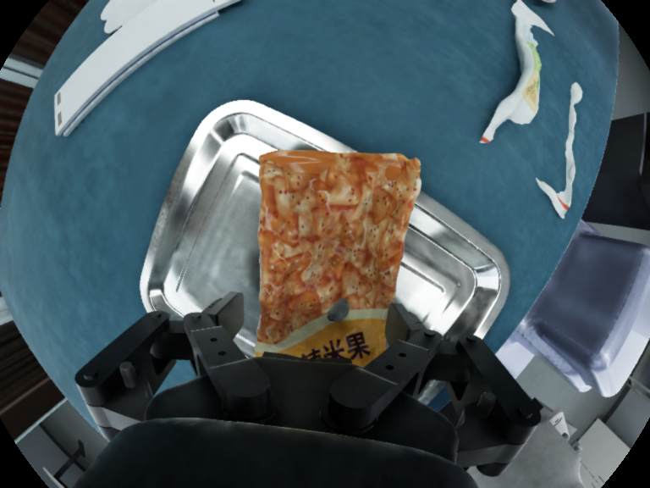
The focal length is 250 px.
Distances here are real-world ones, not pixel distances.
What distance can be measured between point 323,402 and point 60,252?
32.1 cm

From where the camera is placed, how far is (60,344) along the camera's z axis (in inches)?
7.68

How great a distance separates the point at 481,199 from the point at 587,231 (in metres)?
0.381

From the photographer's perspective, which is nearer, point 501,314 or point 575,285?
point 501,314

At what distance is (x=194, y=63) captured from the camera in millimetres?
146

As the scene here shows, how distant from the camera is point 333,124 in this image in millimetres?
153

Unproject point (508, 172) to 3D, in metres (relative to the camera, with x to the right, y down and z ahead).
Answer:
(0.139, -0.054, 0.153)

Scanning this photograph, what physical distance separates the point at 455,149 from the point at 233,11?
211 millimetres

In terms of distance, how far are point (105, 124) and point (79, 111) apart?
0.045 meters

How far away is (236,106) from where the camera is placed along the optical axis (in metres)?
0.141

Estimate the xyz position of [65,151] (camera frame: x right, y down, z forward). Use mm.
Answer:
(-281, -100, 157)

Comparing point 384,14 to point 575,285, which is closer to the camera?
point 384,14

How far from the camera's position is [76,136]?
155 millimetres

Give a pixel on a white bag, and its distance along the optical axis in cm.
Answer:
[516, 108], 13.6 cm

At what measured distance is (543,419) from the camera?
0.556ft

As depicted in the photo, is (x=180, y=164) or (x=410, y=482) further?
(x=180, y=164)

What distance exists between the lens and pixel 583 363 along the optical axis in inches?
7.34

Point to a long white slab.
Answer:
[112, 61]

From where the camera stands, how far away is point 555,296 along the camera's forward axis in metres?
0.288
